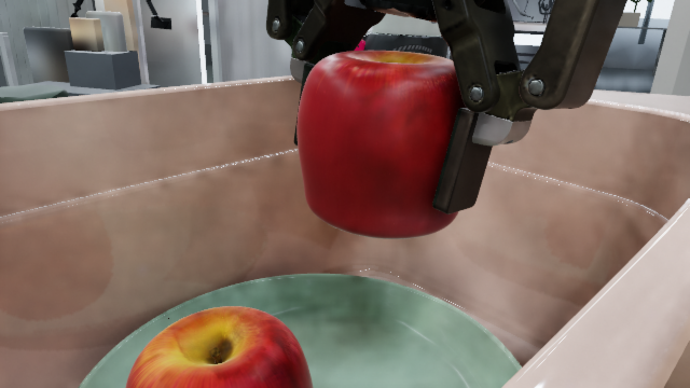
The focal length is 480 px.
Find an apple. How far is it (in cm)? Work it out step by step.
Location: (399, 152)
Endpoints: (297, 137), (447, 149)
Apparent span = sqrt((447 - 297)^2 + (149 - 137)^2) = 150 px
True span: about 5.7 cm
Depth = focal length * true span / apparent span = 480 * 5.7 / 150 = 18.2 cm
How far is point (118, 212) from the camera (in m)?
0.233
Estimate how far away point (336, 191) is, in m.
0.181
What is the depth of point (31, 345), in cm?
21.7
